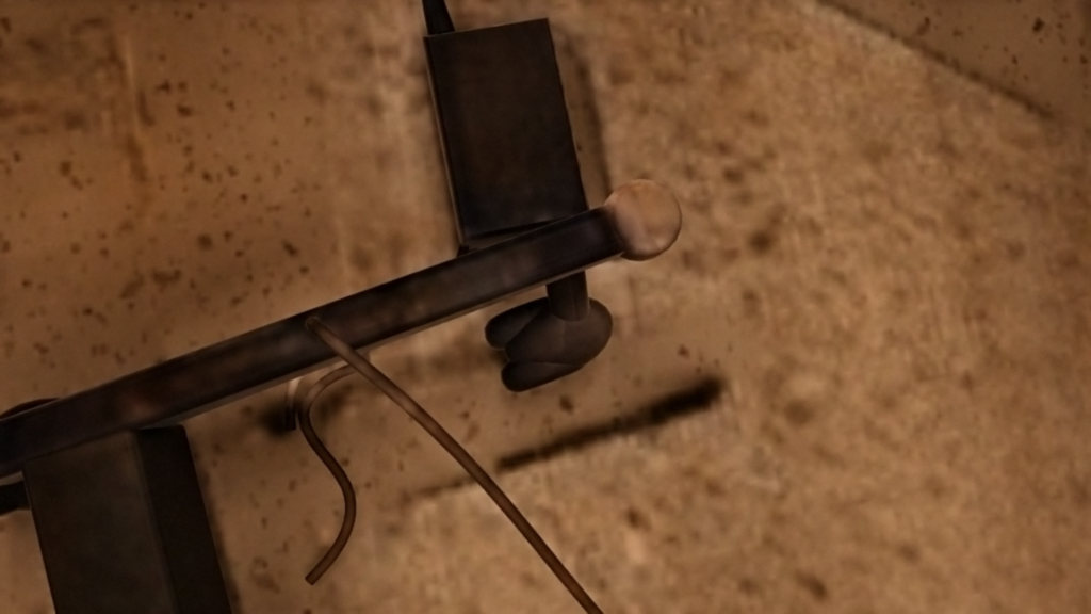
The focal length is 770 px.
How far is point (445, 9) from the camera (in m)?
0.428
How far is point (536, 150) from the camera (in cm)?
41.6
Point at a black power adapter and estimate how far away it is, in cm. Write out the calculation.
Pixel: (515, 187)
Edge pixels: (441, 144), (570, 118)
Size in the image = √((570 − 441)² + (144 − 118)²) = 132 px
Actual size ≈ 7.2 cm
Depth = focal length × actual size ÷ size in the image = 770 × 7.2 ÷ 132 = 42.0 cm
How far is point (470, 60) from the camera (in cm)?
41.8
